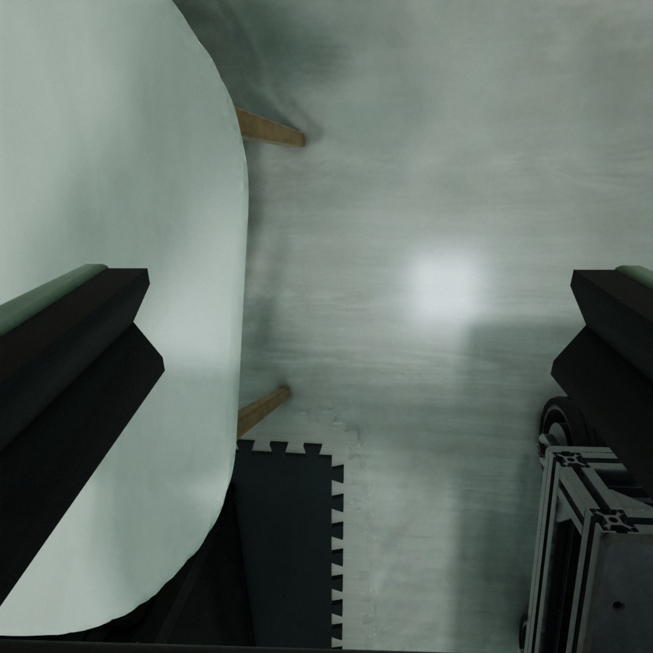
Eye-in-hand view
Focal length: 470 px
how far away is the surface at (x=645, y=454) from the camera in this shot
2.5 in
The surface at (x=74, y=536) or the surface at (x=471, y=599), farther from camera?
the surface at (x=471, y=599)
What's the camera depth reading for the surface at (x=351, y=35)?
23.4 in
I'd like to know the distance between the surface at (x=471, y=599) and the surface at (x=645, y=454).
35.9 in
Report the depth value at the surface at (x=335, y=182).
25.5 in
